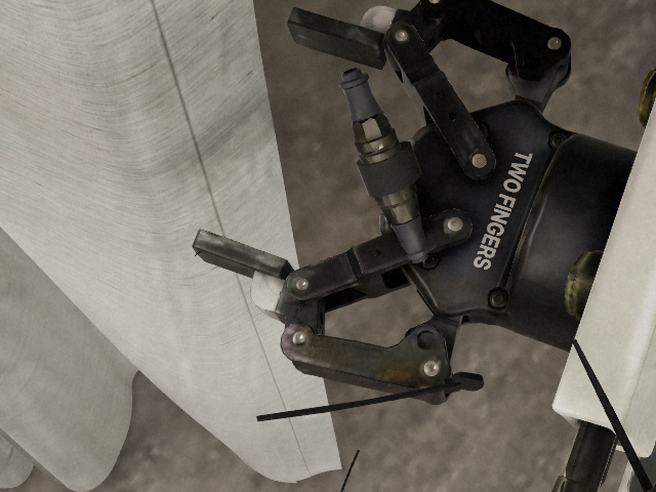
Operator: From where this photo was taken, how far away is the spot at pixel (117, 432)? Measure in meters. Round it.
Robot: Approximately 1.9 m
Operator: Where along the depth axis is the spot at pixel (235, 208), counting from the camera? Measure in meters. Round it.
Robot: Approximately 0.7 m
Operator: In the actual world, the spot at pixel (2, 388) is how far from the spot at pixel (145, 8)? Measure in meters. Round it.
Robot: Approximately 0.9 m
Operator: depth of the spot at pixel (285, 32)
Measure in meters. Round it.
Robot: Approximately 2.1 m
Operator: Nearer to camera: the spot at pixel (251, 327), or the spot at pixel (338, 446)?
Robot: The spot at pixel (251, 327)
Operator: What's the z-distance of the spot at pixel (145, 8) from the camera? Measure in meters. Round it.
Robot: Approximately 0.5 m
